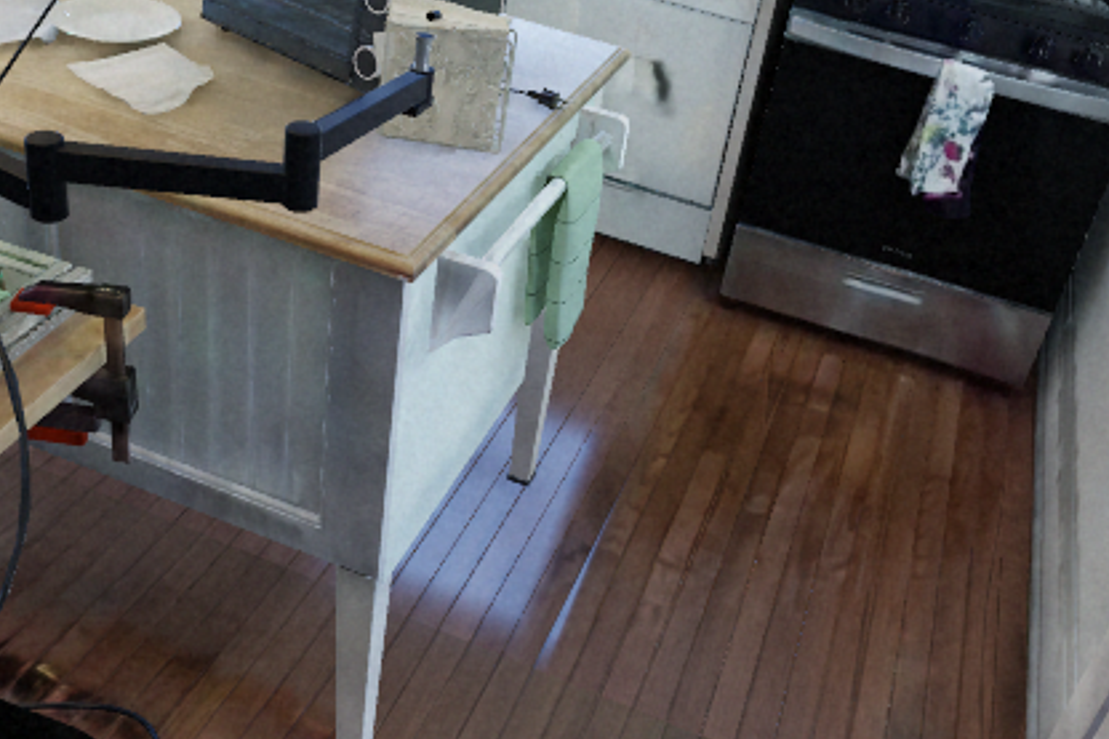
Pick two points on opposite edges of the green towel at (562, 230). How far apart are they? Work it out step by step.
Physical size ≈ 30.1 cm
Endpoints: (545, 338), (577, 144)
Apparent size = √((577 − 545)² + (338 − 144)²) = 197 px
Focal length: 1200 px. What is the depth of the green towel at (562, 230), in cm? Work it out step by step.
Depth = focal length × physical size ÷ apparent size = 1200 × 30.1 ÷ 197 = 183.4 cm
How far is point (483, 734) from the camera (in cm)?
185.3
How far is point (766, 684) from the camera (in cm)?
202.8
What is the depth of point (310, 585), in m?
2.048
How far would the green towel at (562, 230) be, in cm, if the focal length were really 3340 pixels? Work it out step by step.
Depth = focal length × physical size ÷ apparent size = 3340 × 30.1 ÷ 197 = 510.3 cm
